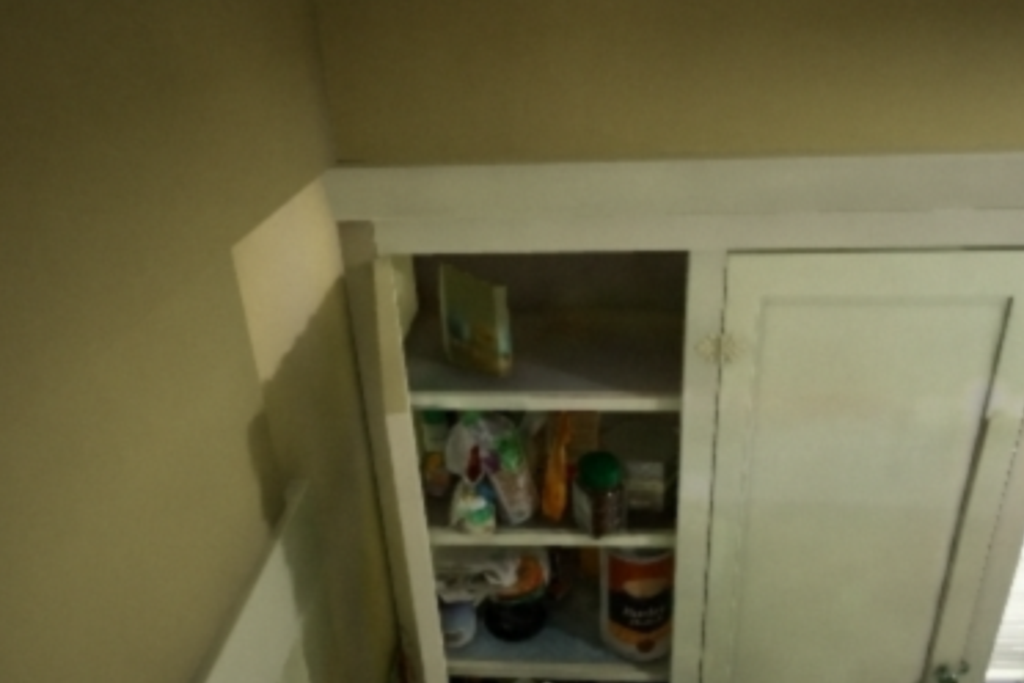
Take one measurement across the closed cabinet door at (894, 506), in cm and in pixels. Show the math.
Physical span ≈ 40.2 cm
Edges: (710, 494), (998, 514)
Apparent span = √((998 - 710)² + (514 - 494)²) = 289 px
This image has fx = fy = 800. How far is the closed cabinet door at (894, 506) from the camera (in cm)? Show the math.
Distance from the camera = focal length · physical span / apparent span = 800 · 40.2 / 289 = 111.3 cm
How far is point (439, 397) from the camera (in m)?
1.142
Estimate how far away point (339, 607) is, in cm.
101.3
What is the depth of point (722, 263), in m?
0.996
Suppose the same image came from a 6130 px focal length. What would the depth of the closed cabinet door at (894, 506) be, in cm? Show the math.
Distance from the camera = focal length · physical span / apparent span = 6130 · 40.2 / 289 = 852.7 cm
